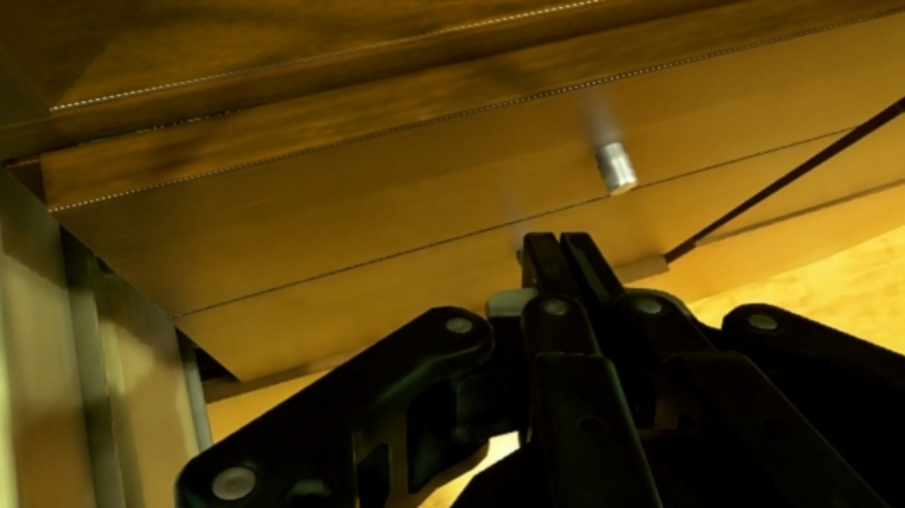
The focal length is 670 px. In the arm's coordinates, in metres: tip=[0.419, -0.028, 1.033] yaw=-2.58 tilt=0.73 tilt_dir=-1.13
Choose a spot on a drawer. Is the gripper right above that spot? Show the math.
Drawer: pixel (380, 169)
Going straight down, the gripper lands at: (372, 434)
Offset right in the image ≈ -0.043 m
Offset up in the image ≈ 0.034 m
Image right, in the arm's axes = (cos(yaw), sin(yaw)) = (cos(-2.58), sin(-2.58)) = (-0.846, -0.533)
Image up, in the arm's axes = (-sin(yaw), cos(yaw)) = (0.533, -0.846)
Move = offset right · image right + offset up · image up = -0.043 · (-0.846, -0.533) + 0.034 · (0.533, -0.846) = (0.054, -0.006) m
New position = tip + move = (0.419, -0.028) + (0.054, -0.006) = (0.473, -0.034) m
Length of the move = √(0.054² + (-0.006)²) = 0.054 m
Lined up (within 0.02 m)? 0.054 ≥ 0.02, so no
